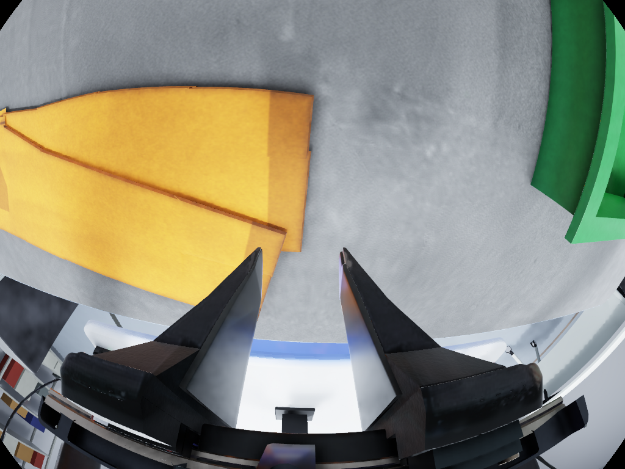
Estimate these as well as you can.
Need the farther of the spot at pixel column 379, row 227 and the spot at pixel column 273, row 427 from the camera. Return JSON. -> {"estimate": "spot at pixel column 273, row 427"}
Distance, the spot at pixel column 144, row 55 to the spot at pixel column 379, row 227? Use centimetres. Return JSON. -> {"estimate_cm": 20.4}
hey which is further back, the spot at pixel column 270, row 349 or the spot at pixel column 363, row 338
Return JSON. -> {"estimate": "spot at pixel column 270, row 349"}
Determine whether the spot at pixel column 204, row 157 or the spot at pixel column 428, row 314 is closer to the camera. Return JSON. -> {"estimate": "spot at pixel column 204, row 157"}
